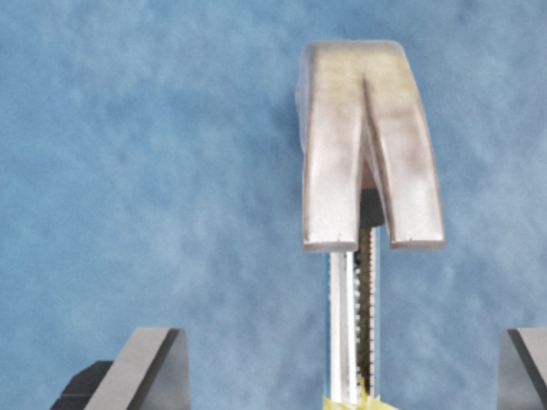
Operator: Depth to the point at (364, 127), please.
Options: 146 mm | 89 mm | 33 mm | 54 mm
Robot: 146 mm
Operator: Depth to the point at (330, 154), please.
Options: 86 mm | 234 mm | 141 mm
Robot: 141 mm
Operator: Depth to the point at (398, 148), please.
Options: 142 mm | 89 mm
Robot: 142 mm
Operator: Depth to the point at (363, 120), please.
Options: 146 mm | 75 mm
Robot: 146 mm
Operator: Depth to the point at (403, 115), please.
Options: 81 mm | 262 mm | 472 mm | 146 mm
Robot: 146 mm
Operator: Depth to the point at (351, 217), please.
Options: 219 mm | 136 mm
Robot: 136 mm
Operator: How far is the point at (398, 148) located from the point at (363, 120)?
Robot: 9 mm
